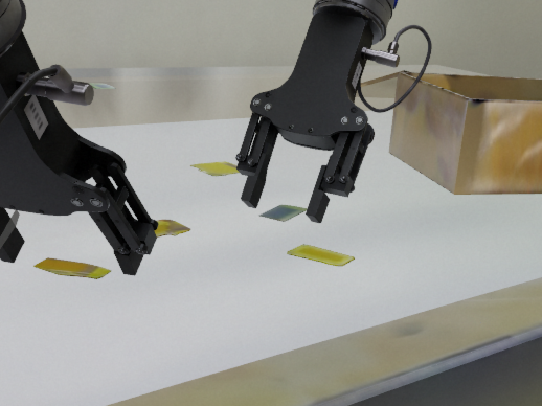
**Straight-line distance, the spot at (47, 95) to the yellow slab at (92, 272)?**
13 centimetres

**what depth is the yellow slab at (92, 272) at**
42 centimetres

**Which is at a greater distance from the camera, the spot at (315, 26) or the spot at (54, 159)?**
the spot at (315, 26)

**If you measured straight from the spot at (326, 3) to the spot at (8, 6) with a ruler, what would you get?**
31 centimetres

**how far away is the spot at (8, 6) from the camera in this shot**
30 centimetres

